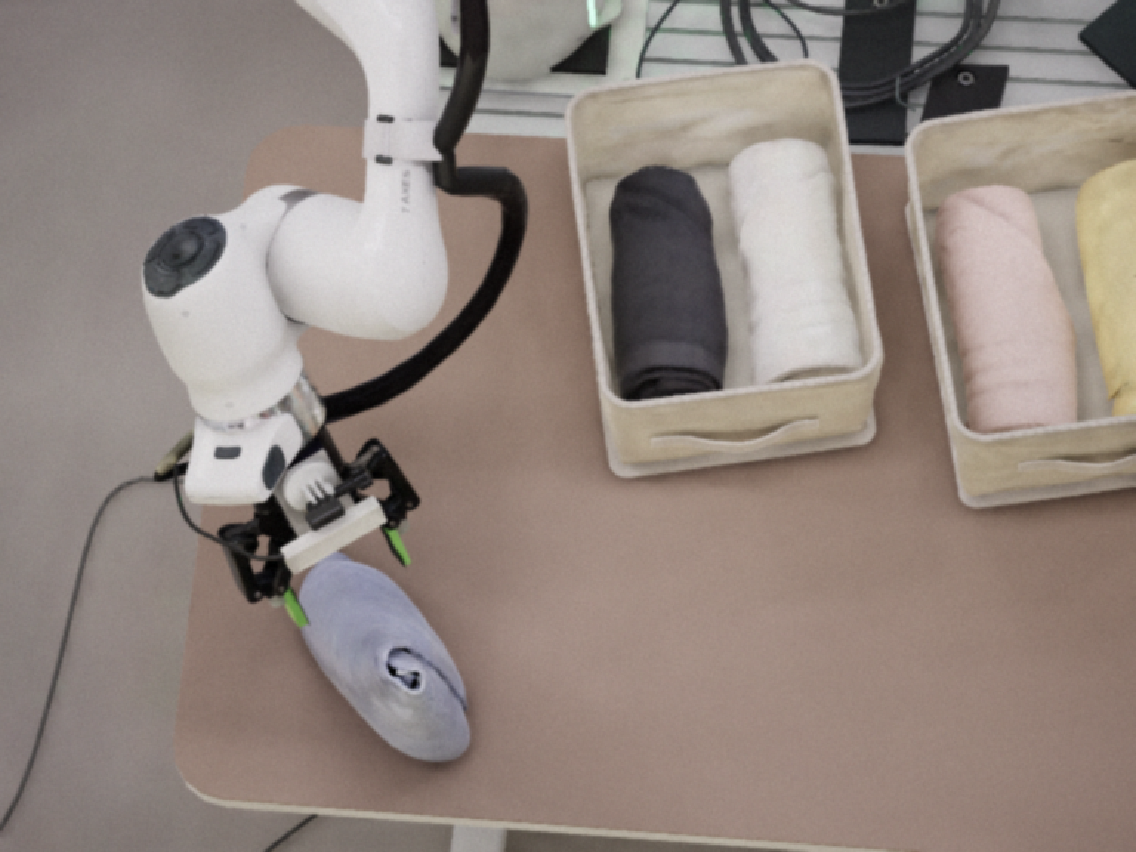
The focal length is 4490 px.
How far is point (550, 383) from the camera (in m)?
3.653
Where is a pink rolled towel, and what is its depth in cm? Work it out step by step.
Pixel: (1039, 354)
Opposite edges: (951, 317), (1060, 298)
Apparent span = sqrt((1060 - 951)**2 + (317 - 298)**2) = 111 px
Real span ~ 8.8 cm
Depth = focal length * real span / apparent span = 4490 * 8.8 / 111 = 356.0 cm
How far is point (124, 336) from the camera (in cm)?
469.7
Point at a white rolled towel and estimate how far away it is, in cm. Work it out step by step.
Pixel: (763, 175)
Opposite edges: (741, 265), (841, 252)
Apparent span = sqrt((841 - 741)**2 + (265 - 252)**2) = 101 px
Real span ~ 8.1 cm
Depth = focal length * real span / apparent span = 4490 * 8.1 / 101 = 360.1 cm
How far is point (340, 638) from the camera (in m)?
3.468
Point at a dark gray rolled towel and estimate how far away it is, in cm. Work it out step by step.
Pixel: (667, 346)
Opposite edges: (611, 286), (720, 275)
Apparent span = sqrt((720 - 611)**2 + (286 - 275)**2) = 110 px
Real span ~ 8.8 cm
Depth = focal length * real span / apparent span = 4490 * 8.8 / 110 = 359.2 cm
